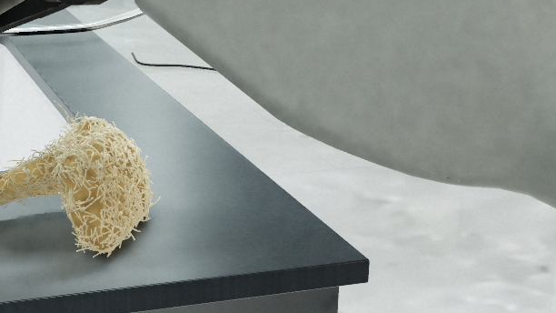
**What's the straight distance from point (242, 239) over to point (413, 170)?
(A) 24.4 centimeters (B) 8.8 centimeters (C) 14.7 centimeters**
A

**Is it more than 100 centimeters from the camera to point (60, 277)?
(A) Yes (B) No**
B

**Distance of point (60, 277) relative to point (195, 261)?
(A) 22.5 centimeters (B) 6.1 centimeters (C) 11.7 centimeters**
B

**I want to know how far point (195, 261) is from the camera.
(A) 226.1 centimeters (B) 108.1 centimeters (C) 24.7 centimeters (D) 51.7 centimeters**
D

